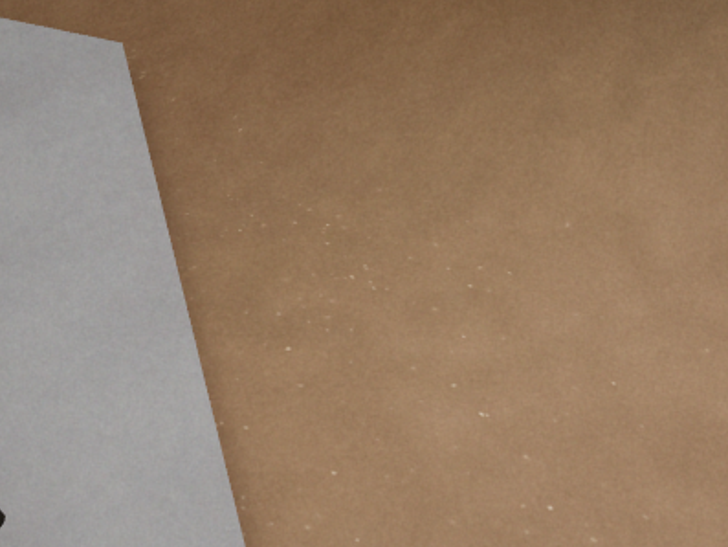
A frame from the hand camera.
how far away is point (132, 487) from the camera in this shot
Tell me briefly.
It's roughly 15.4 in from the lens.
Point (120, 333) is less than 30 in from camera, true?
Yes.
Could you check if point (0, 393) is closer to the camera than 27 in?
Yes.
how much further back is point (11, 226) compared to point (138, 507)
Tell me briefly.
The gap is 4.9 in.
